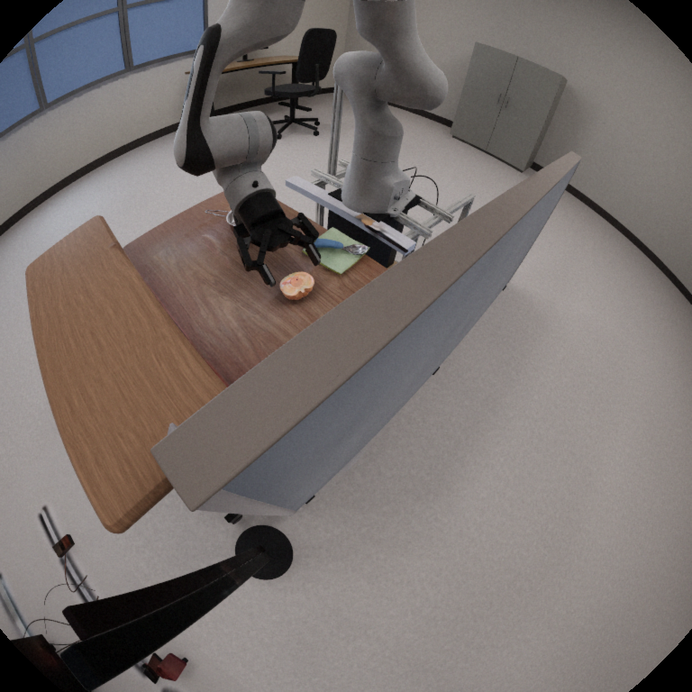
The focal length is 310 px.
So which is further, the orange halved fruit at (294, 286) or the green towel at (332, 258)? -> The farther one is the green towel.
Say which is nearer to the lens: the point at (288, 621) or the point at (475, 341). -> Pretty sure it's the point at (288, 621).
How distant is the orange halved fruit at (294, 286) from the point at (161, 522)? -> Around 36.8 inches.
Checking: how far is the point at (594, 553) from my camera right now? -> Roughly 31.9 inches.
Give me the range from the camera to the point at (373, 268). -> It's roughly 24.2 inches from the lens.
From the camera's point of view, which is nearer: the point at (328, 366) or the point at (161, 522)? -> The point at (328, 366) is nearer the lens.
